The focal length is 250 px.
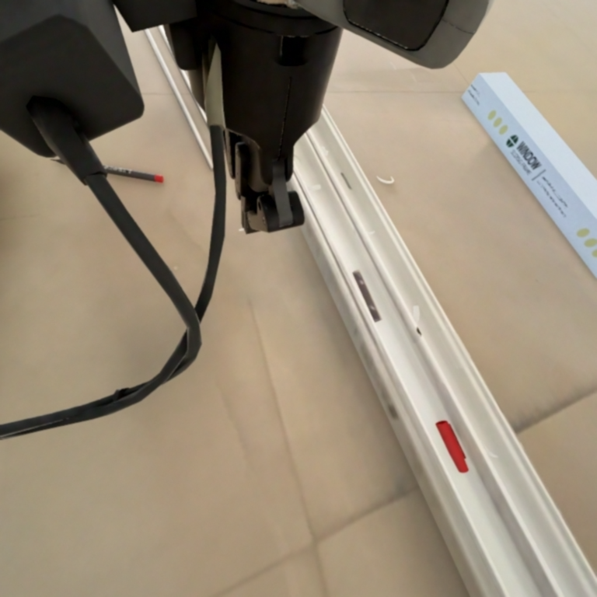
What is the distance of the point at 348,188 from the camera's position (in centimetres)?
35.0

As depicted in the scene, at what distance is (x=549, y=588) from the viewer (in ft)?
0.677

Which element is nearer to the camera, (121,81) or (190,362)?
(121,81)

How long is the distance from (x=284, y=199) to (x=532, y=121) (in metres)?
0.611

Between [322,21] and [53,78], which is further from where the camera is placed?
[322,21]

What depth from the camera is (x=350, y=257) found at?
0.310 m

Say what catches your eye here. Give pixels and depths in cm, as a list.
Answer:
- white profile length [504, 114]: 48.3 cm
- long thin strip [193, 129]: 36.5 cm
- red marker cap [453, 452]: 24.1 cm
- grey marker pen [157, 178]: 32.4 cm

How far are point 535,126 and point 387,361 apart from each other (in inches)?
22.38

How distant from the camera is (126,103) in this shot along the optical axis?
0.071 m

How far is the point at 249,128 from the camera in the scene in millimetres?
128

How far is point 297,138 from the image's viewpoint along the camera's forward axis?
142 millimetres

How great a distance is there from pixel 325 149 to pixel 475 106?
404 millimetres

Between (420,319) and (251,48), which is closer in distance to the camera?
(251,48)

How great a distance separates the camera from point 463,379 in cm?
27.6

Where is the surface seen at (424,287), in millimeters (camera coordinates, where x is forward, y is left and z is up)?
(288, -144, 13)

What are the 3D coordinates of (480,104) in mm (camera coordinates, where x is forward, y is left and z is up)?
(515, -369, 394)

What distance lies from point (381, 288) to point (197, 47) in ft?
0.825

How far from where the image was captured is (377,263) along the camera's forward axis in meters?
0.287
